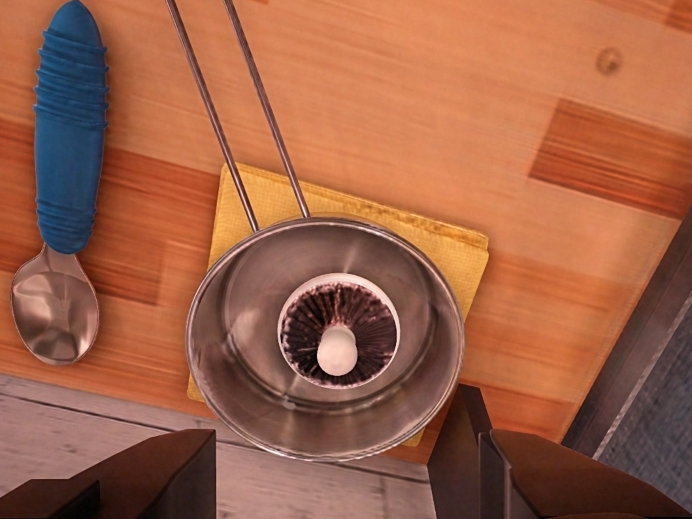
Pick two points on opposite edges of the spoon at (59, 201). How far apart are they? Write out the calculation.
Actual size ≈ 13.9 cm
Edge pixels: (52, 365), (68, 2)
Apparent size = √((68 - 52)² + (365 - 2)²) = 363 px
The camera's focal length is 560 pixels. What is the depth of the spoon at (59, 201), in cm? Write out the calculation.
Distance from the camera = focal length × actual size / apparent size = 560 × 13.9 / 363 = 21.4 cm
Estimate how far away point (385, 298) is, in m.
0.202
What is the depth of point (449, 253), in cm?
21.8
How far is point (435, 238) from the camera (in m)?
0.215
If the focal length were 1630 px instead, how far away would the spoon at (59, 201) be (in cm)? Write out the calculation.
Distance from the camera = focal length × actual size / apparent size = 1630 × 13.9 / 363 = 62.4 cm
